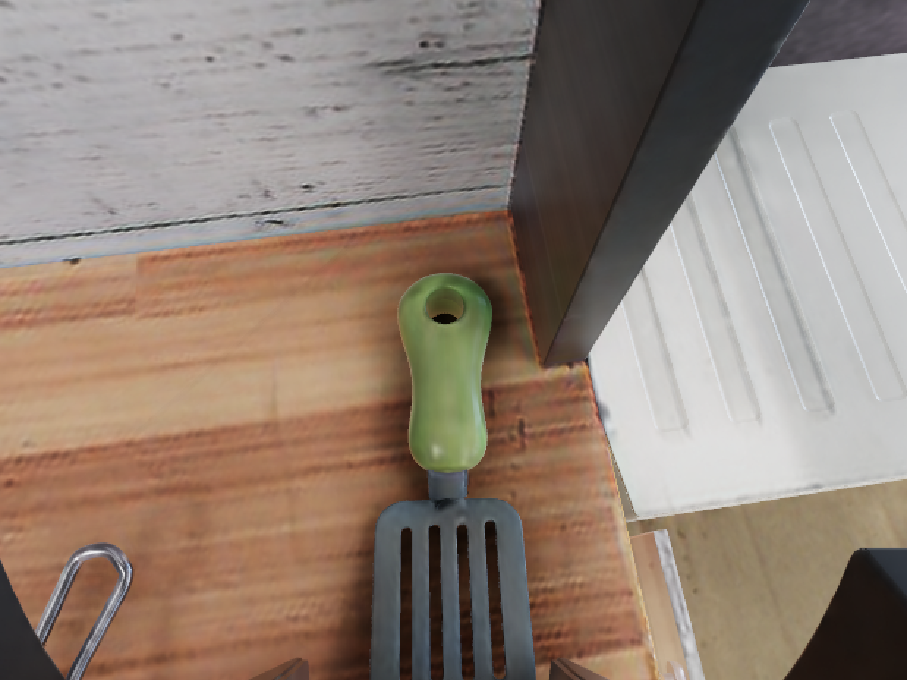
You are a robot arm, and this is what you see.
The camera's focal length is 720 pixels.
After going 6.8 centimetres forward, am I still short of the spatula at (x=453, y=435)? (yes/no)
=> No.
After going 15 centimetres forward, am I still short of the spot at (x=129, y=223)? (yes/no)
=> No.
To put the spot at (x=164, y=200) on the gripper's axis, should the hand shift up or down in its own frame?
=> Up.
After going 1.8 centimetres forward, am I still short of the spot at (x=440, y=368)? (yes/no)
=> Yes.
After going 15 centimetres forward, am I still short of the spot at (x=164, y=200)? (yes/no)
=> No.
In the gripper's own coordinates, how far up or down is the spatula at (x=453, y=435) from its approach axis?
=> 3.6 centimetres up.
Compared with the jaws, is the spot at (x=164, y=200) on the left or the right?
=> left
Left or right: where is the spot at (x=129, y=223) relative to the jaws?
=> left
